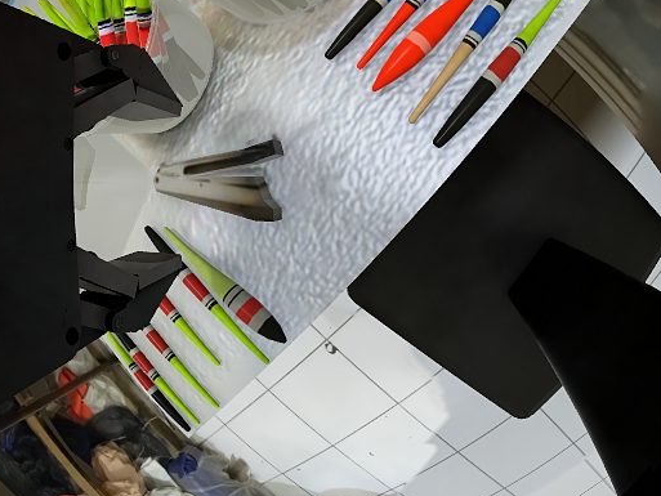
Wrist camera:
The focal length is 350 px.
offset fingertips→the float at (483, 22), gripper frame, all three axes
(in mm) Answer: 159 millimeters to the right / 85 millimeters up / 12 millimeters forward
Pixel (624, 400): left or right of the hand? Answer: right
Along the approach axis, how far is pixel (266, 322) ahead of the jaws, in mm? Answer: ~33 millimeters
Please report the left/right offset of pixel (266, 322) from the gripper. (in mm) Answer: 43 millimeters to the right
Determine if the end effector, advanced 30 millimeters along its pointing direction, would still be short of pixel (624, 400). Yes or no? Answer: yes
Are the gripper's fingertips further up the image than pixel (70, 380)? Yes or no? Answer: yes
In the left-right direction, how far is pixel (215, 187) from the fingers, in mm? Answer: 13 millimeters to the right
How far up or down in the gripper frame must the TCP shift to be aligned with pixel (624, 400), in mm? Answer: 167 millimeters down
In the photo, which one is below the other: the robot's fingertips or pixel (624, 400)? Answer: pixel (624, 400)
